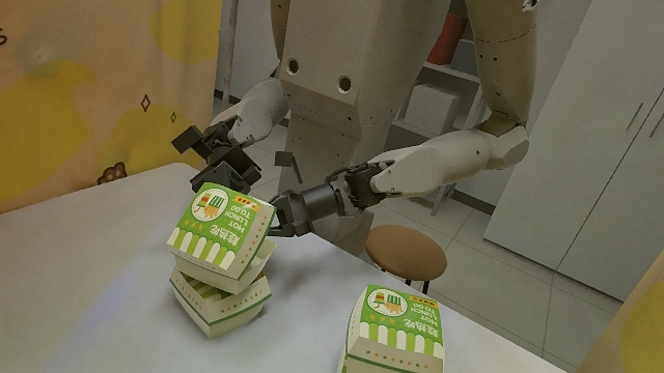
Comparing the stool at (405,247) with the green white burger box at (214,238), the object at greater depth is the stool.
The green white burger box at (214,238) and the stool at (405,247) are 101 centimeters apart.
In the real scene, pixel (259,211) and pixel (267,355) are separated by 22 centimeters, point to point.
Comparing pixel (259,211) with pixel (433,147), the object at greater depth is pixel (433,147).
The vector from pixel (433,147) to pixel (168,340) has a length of 55 centimeters.
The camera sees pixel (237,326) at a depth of 61 centimeters.
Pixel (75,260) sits 66 centimeters from the camera.
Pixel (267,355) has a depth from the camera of 58 centimeters.
